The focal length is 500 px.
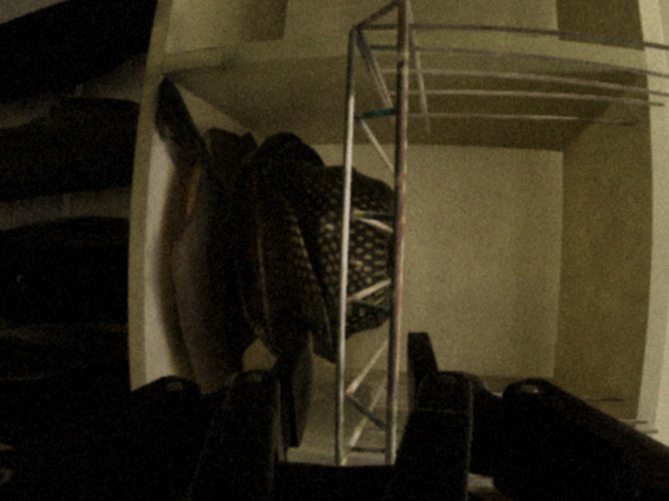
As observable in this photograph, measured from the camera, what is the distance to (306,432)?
16.23 inches

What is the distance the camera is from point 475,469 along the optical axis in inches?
4.02

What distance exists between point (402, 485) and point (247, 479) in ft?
0.073

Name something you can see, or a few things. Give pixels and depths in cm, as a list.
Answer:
- dark hanging garment (91, 309): 67.2 cm
- wire basket (400, 94): 20.8 cm
- brown hat (258, 262): 40.6 cm

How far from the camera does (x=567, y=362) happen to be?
53.8 centimetres

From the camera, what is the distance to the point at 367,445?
38.5 centimetres

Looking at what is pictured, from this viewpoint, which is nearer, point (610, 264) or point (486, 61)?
point (486, 61)

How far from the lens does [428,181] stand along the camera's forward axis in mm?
652

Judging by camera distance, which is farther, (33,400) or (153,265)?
(33,400)

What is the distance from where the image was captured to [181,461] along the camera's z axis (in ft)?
0.350

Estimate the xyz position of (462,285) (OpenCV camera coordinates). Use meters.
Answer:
(0.169, 0.045, 0.639)

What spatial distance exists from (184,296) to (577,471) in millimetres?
385

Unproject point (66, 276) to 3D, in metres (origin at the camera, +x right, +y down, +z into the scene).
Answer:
(-0.405, 0.033, 0.678)

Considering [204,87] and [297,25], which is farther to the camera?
[297,25]

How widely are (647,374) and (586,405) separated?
0.956 ft

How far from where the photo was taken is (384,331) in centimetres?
66.1

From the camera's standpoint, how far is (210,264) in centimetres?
47.8

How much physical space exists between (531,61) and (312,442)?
350 mm
